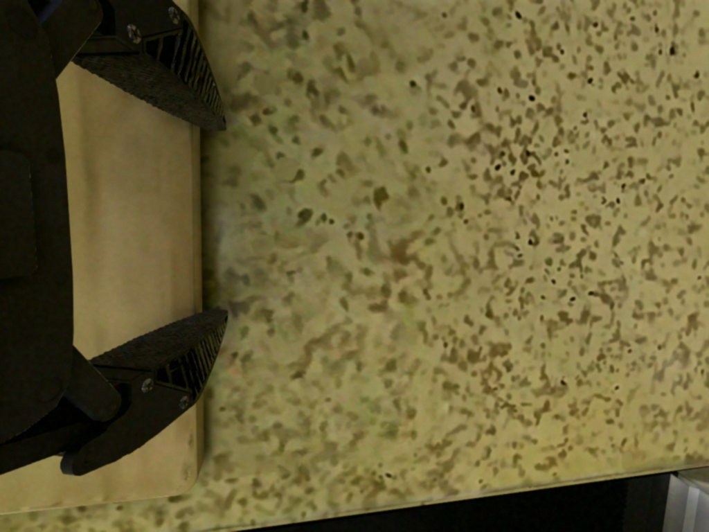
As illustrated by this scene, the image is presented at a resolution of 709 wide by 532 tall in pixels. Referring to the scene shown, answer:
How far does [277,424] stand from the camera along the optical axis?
206 mm

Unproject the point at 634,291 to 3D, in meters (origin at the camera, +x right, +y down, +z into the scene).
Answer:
(0.207, 0.019, 0.247)

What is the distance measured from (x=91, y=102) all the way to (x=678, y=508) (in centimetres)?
48.0

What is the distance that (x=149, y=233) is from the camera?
165 mm

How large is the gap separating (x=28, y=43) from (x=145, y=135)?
0.111m

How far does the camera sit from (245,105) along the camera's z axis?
182 mm

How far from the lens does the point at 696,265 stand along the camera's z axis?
0.837ft

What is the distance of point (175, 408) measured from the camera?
0.127 m

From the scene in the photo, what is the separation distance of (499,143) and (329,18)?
124mm

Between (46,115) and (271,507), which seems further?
(271,507)

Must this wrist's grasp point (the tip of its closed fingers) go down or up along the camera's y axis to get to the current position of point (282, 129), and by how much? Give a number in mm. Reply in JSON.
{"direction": "up", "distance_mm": 51}

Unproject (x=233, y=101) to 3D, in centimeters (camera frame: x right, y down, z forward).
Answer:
(-6.5, -8.9, 18.0)

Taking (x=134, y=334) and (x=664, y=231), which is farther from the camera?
(x=664, y=231)

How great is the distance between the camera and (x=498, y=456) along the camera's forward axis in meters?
0.240

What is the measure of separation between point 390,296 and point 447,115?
4.59 inches

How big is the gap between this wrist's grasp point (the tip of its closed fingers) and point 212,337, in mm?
71

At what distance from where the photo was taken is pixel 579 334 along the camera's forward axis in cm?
24.2

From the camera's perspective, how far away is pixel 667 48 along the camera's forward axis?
0.229 metres

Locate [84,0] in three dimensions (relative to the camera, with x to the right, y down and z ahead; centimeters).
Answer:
(-6.7, -6.6, 8.3)

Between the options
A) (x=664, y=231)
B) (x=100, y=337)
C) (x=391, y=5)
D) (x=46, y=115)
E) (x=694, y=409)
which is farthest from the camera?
(x=694, y=409)

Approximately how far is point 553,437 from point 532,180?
188 millimetres

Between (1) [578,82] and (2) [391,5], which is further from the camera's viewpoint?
(1) [578,82]

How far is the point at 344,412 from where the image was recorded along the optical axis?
21.3 cm

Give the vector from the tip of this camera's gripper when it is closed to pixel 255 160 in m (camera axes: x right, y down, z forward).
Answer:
(0.014, -0.034, -0.010)

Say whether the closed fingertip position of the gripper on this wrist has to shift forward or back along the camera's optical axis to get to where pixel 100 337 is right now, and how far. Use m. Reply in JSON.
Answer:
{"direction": "back", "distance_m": 0.030}

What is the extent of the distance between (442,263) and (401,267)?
2.8cm

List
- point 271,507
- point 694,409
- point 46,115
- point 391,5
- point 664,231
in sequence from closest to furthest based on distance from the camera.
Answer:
1. point 46,115
2. point 391,5
3. point 271,507
4. point 664,231
5. point 694,409
